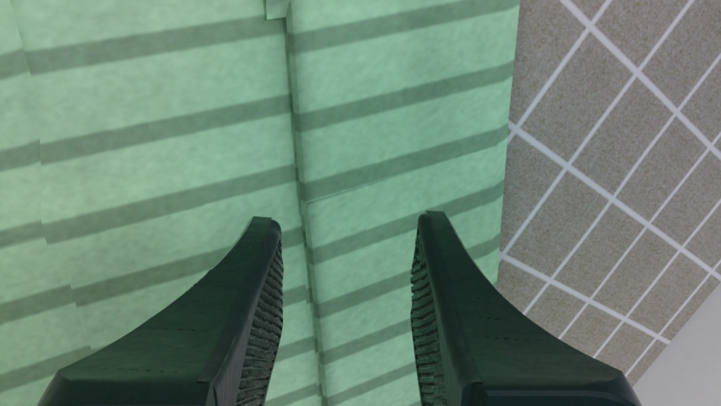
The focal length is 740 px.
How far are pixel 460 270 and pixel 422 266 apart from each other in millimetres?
14

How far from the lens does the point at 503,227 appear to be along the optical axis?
31.7 centimetres

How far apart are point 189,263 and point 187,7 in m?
0.085

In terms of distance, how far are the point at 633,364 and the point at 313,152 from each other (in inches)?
11.00

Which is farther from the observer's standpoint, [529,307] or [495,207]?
[529,307]

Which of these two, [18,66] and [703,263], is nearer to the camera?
[18,66]

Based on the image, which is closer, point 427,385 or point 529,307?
point 427,385

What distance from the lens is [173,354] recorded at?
103 millimetres

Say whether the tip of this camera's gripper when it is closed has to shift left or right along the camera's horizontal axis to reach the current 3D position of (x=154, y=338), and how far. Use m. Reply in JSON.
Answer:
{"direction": "left", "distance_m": 0.028}

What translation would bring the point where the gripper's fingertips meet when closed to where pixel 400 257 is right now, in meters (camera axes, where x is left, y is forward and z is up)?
(-0.018, 0.118, -0.009)

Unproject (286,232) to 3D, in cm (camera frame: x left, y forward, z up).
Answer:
(2.6, 25.7, -1.0)

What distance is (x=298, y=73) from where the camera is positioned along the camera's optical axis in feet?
0.732

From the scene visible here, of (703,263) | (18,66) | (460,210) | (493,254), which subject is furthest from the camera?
(703,263)

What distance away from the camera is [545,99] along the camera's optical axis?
0.953ft

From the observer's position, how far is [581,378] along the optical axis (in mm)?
95

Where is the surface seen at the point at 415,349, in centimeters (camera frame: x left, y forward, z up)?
(-1.2, 15.5, -3.1)

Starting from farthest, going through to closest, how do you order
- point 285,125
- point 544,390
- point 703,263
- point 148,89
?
1. point 703,263
2. point 285,125
3. point 148,89
4. point 544,390

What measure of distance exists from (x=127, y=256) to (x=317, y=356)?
9.5 cm

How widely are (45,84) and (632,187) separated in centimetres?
26.0

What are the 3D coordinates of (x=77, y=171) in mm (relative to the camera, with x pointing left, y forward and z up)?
(81, 211, 9)

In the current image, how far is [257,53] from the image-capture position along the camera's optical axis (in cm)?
21.9

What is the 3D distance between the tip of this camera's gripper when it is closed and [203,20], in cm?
8.6

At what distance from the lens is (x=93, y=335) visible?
0.241 meters

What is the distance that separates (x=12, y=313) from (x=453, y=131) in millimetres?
156

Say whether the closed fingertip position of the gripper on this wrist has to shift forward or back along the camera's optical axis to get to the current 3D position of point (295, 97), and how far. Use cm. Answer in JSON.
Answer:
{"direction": "forward", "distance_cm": 6.4}

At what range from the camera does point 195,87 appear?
0.215 m

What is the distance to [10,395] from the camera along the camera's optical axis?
0.238 meters
